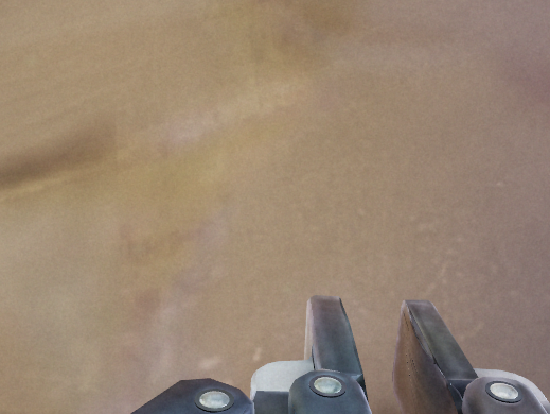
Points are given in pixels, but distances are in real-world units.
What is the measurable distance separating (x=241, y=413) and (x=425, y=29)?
0.794 ft

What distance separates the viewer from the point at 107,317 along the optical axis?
277mm

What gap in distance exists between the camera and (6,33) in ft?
1.077

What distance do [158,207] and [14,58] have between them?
3.68 inches

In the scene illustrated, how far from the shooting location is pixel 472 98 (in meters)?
0.311

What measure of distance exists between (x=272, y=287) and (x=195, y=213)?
4.1cm

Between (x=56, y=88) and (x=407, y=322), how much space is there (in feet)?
0.675

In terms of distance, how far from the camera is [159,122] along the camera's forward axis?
1.014ft

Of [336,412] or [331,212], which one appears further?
[331,212]

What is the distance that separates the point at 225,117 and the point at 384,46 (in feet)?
0.237

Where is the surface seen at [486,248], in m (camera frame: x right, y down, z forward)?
(0.077, 0.015, 0.285)

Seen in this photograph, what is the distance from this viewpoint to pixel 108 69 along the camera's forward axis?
0.320 metres

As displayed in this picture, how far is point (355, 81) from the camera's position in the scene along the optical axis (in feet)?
1.034

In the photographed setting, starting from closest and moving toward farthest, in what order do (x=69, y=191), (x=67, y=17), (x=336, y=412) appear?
(x=336, y=412) < (x=69, y=191) < (x=67, y=17)

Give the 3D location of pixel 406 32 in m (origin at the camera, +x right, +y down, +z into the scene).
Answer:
(0.054, -0.072, 0.325)

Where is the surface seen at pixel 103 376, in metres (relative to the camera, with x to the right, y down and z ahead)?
(-0.059, 0.058, 0.268)

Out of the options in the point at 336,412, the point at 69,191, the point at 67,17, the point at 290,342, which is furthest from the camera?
the point at 67,17

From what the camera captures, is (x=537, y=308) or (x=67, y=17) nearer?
(x=537, y=308)

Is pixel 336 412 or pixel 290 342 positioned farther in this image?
pixel 290 342

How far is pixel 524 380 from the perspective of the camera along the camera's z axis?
0.143 metres

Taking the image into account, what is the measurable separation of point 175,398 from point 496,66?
0.240 metres

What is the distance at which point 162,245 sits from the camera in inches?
11.32

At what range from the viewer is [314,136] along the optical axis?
1.001 ft
